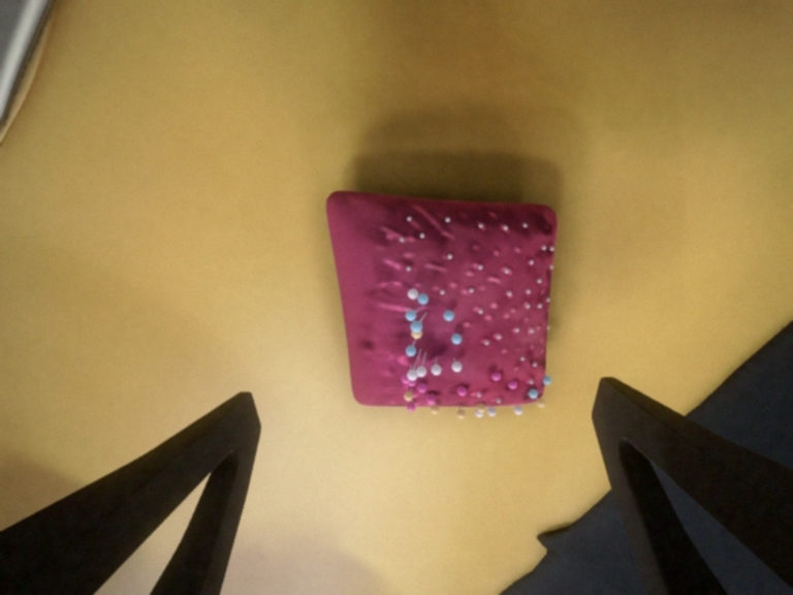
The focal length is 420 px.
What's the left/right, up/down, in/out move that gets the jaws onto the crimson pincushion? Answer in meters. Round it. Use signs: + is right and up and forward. 0.02, 0.01, 0.05
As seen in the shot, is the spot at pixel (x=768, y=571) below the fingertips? yes
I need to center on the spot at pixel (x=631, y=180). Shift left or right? right
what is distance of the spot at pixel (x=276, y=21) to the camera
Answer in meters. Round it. 0.16
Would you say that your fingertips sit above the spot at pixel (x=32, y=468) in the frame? yes
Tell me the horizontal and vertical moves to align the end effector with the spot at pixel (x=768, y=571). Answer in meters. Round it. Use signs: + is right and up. 0.19, -0.15
